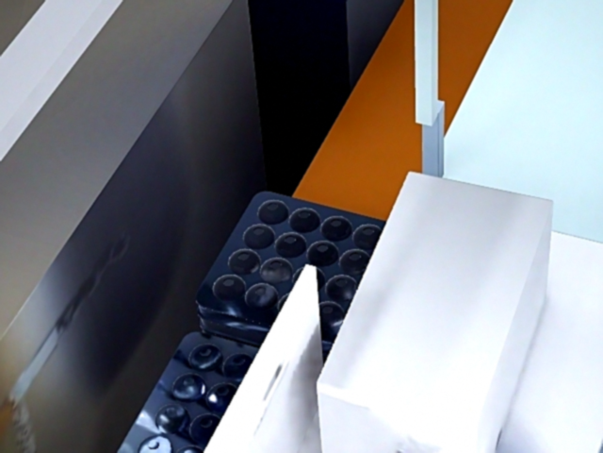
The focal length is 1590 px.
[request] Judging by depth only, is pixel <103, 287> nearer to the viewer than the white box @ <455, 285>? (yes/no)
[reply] No.
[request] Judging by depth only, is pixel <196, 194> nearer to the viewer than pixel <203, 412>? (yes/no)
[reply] No.
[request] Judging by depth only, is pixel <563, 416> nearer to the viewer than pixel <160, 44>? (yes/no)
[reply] Yes.
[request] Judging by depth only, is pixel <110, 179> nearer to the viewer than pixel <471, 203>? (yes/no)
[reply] No.
